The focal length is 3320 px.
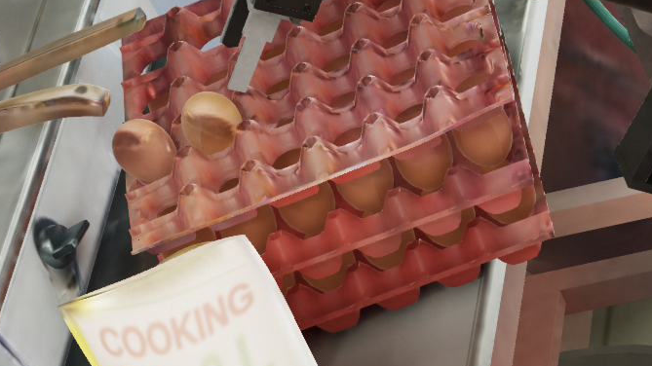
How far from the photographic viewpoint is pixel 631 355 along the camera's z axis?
133.41 inches

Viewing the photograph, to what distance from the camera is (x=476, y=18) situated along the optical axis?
2404 mm

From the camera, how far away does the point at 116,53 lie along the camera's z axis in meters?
2.709

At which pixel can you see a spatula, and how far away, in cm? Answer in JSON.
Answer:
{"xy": [51, 55], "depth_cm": 234.1}

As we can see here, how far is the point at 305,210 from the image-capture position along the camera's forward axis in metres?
2.381

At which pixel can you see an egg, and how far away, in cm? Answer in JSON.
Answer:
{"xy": [210, 112], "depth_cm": 238.6}

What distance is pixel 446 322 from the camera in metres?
2.375

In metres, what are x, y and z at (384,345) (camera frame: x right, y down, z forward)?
(0.042, 0.117, 2.383)

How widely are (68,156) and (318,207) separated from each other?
0.286 m

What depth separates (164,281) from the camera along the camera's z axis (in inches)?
82.80

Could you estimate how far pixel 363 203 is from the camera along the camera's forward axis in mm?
2384

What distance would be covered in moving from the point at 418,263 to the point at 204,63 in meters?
0.248

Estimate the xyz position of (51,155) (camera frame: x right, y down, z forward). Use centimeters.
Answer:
(-21.2, -2.1, 256.8)

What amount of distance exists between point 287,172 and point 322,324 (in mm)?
124

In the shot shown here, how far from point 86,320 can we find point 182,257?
7.8 centimetres

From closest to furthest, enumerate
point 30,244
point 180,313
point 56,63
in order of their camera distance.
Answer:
point 180,313 < point 56,63 < point 30,244

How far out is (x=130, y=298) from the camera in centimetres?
210.9

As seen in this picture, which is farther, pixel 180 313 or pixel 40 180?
pixel 40 180

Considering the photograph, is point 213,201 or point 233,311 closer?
point 233,311
